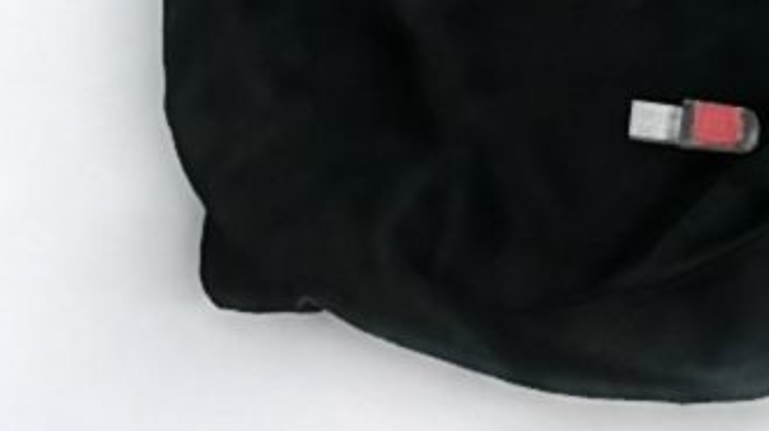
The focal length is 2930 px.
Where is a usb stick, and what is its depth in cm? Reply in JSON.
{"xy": [739, 129], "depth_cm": 91.9}
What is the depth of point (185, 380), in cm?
93.8
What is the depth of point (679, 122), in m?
0.924
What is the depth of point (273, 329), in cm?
94.1
